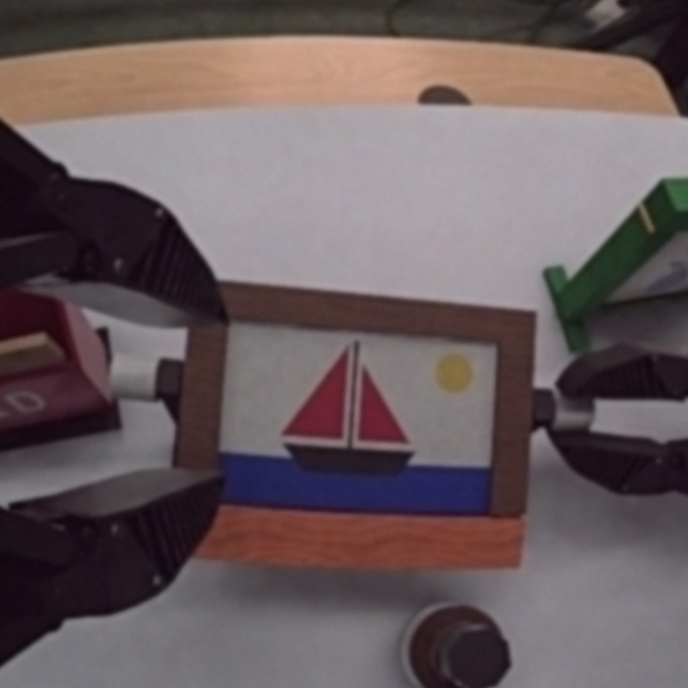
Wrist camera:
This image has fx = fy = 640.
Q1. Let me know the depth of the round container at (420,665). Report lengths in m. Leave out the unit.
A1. 0.297

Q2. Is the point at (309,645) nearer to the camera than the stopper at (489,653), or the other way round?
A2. stopper at (489,653)

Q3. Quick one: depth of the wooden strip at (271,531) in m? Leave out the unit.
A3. 0.272

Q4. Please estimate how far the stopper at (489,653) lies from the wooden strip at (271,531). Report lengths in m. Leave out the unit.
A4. 0.116

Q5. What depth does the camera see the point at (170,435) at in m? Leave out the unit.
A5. 0.361

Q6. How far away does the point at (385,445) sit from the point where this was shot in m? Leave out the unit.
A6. 0.282

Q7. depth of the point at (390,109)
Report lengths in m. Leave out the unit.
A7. 0.467

